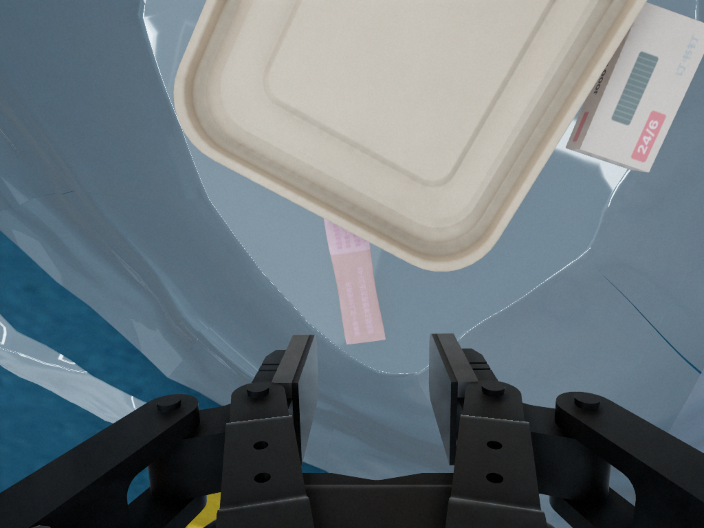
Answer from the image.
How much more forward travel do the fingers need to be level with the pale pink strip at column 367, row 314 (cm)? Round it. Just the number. 8
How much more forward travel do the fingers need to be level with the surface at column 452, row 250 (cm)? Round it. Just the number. 5
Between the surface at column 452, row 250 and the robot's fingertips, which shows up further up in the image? the surface at column 452, row 250
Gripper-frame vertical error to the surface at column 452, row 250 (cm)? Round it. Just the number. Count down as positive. -3
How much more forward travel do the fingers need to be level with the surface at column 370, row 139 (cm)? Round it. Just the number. 3
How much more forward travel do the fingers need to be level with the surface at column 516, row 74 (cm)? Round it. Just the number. 3
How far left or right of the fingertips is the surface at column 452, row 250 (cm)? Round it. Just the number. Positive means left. -3
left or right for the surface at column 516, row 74 right
